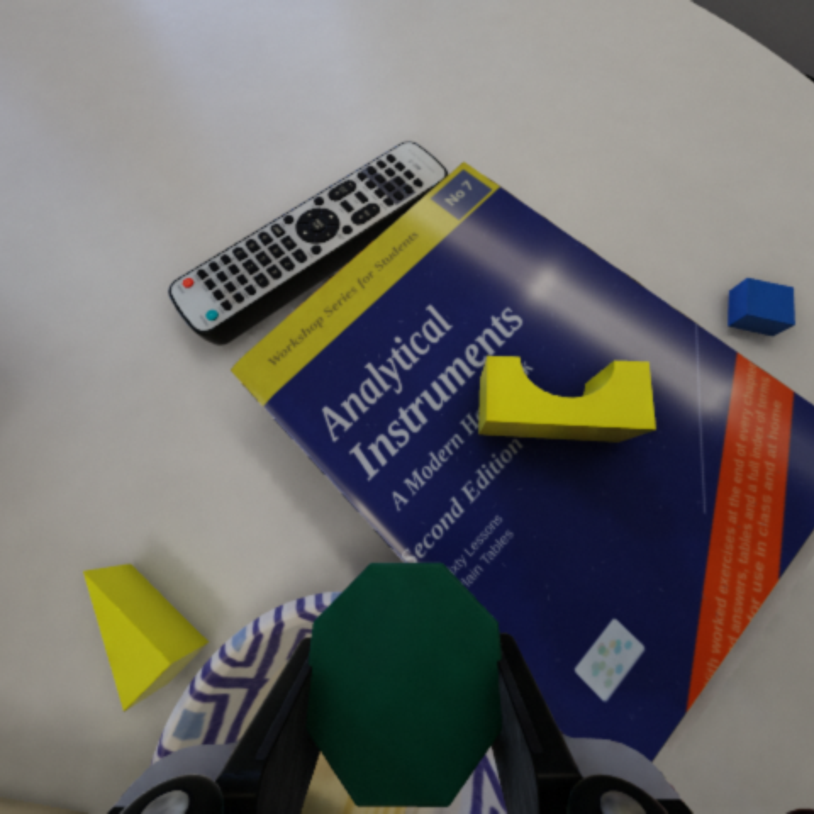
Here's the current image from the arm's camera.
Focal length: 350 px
Would the green octagonal block located at column 409, row 653 go between two walls 1.6 cm apart?
=> No
Let me know the length of the yellow wedge located at column 150, row 640. Give it in cm. Digits only.
=> 6.2
Compute the depth of the blue block located at column 757, row 295 in camera coordinates. Give it in cm. Digits only.
=> 22.2
Camera-to-yellow block located at column 502, row 390 range, in cm? Digits only.
=> 13.6
